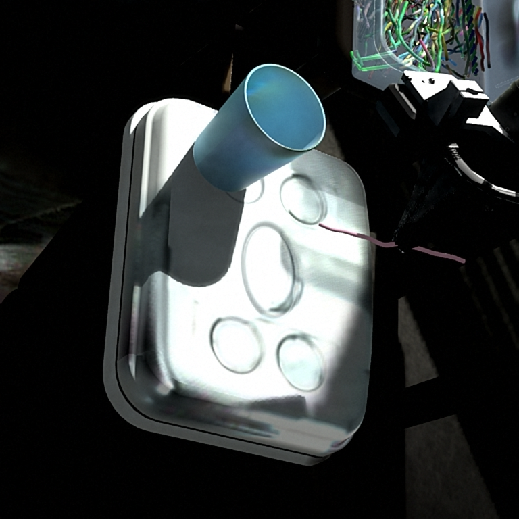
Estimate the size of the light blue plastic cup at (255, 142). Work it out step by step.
Real span ≈ 10.6 cm
Opposite edges: (218, 189), (305, 81)
Apparent span = √((305 − 218)² + (189 − 81)²) = 139 px
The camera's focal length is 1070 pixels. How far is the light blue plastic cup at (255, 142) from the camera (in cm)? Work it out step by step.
Depth = focal length × real span ÷ apparent span = 1070 × 10.6 ÷ 139 = 81.6 cm
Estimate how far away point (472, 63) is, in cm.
99.0
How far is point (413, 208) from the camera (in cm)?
73.5
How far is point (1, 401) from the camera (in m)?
1.04
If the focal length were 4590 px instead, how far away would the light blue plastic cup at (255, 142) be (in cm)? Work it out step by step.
Depth = focal length × real span ÷ apparent span = 4590 × 10.6 ÷ 139 = 350.0 cm
